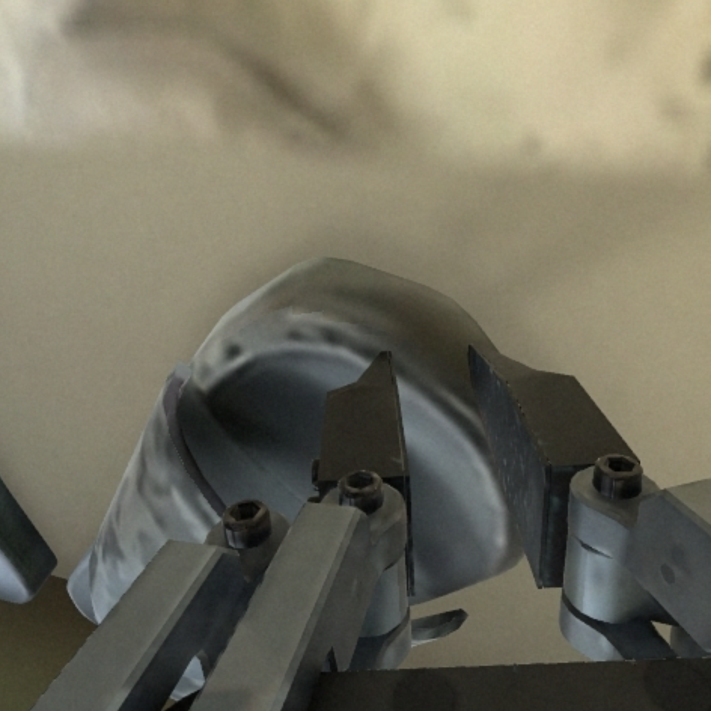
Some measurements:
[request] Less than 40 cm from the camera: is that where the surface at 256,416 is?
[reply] Yes
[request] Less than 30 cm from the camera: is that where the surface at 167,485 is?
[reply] Yes
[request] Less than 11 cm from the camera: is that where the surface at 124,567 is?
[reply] No
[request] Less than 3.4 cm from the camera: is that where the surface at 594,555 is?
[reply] No
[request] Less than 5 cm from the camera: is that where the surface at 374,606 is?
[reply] No
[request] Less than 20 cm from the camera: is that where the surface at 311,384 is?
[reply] Yes
